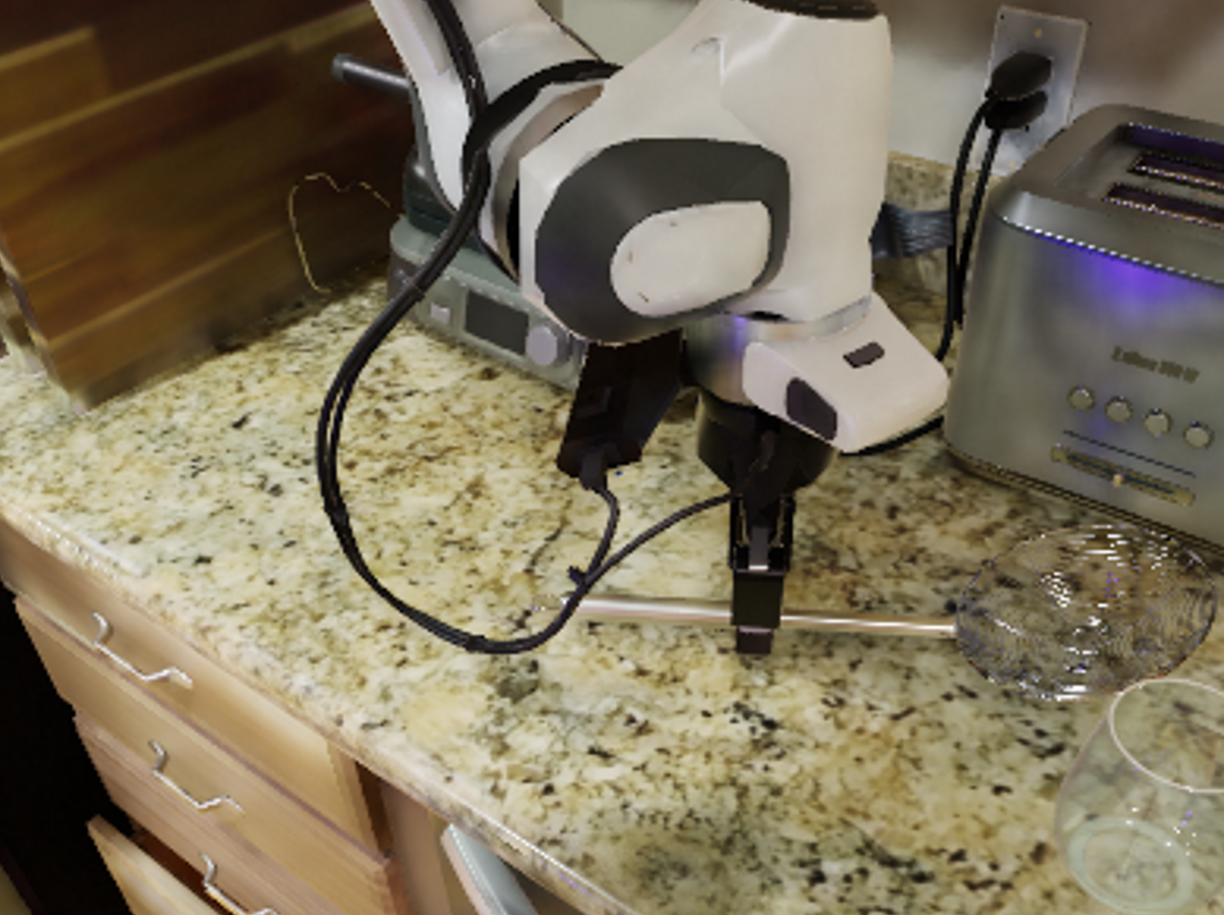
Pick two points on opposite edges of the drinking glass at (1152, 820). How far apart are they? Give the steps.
Actual size ≈ 11.1 cm
Edge pixels: (1109, 908), (1217, 692)
Apparent size = √((1217 − 1109)² + (908 − 692)²) = 241 px
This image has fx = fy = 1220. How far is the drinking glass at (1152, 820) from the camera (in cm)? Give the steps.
Distance from the camera = focal length × actual size ÷ apparent size = 1220 × 11.1 ÷ 241 = 56.2 cm
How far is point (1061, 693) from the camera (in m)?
0.697
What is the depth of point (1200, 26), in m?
0.813
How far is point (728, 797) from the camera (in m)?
0.652
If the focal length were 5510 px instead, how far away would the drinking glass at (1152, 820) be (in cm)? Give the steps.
Distance from the camera = focal length × actual size ÷ apparent size = 5510 × 11.1 ÷ 241 = 253.8 cm
